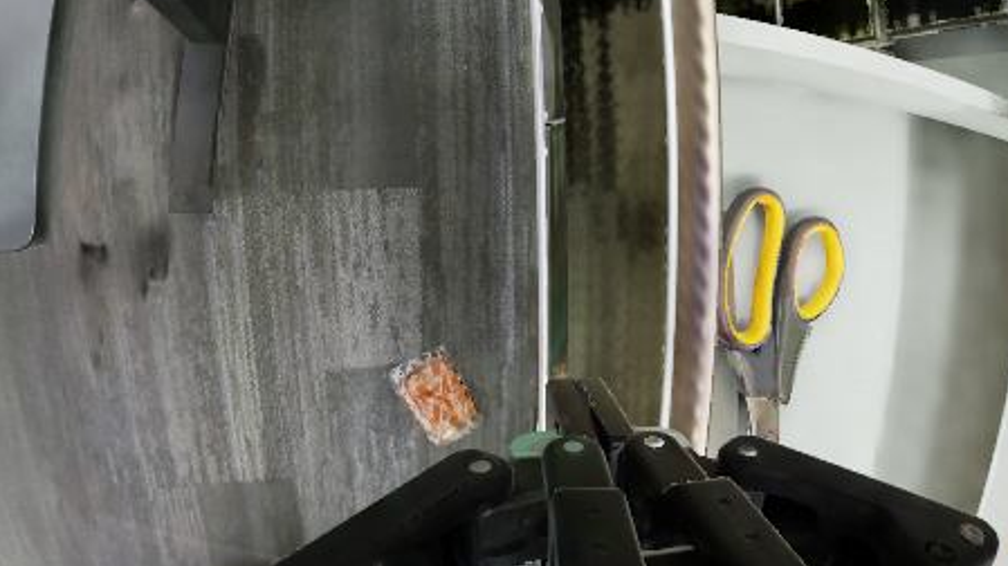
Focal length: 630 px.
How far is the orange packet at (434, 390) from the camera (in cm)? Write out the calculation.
Real size ≈ 15.7 cm
Opposite edges: (414, 357), (458, 430)
Size in pixels = sqrt((458 - 414)^2 + (430 - 357)^2) = 85 px
Depth = focal length * real size / size in pixels = 630 * 15.7 / 85 = 116.4 cm
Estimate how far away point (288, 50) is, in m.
0.892
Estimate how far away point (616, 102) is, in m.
0.183
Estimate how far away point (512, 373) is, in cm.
111.7
